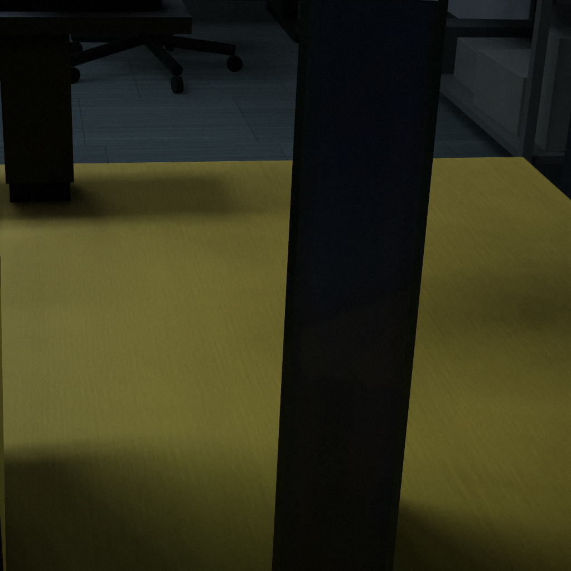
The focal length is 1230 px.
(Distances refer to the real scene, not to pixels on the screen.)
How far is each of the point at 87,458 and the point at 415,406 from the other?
0.182 metres

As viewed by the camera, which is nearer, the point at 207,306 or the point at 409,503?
the point at 409,503

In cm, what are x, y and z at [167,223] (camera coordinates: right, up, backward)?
(-8.7, 4.6, -91.2)

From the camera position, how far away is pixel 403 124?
1.171 ft

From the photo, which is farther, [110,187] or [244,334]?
[110,187]

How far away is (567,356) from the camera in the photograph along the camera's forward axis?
741mm

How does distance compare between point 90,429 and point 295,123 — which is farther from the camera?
point 90,429

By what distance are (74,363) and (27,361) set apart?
2.7cm

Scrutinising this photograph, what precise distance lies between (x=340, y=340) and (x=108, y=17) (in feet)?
1.796

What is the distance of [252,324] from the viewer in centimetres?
76.1

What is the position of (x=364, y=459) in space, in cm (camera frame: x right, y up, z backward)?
(2.6, -5.7, -40.1)

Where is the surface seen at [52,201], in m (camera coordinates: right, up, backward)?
(-0.179, 0.065, -0.944)

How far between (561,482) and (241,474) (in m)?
0.159

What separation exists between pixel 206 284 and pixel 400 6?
0.484 m

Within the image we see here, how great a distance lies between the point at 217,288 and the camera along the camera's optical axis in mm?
810

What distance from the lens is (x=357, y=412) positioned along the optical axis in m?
0.395

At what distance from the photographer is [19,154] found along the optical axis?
92.1 cm

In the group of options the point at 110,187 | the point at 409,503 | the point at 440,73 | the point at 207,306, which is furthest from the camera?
the point at 110,187

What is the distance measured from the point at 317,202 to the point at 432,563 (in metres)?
0.240

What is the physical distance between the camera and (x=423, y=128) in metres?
0.357

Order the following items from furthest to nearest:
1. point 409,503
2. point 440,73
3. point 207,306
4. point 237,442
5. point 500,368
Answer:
point 207,306 > point 500,368 > point 237,442 > point 409,503 > point 440,73

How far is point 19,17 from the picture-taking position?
2.820 feet

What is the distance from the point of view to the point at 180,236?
0.890 meters
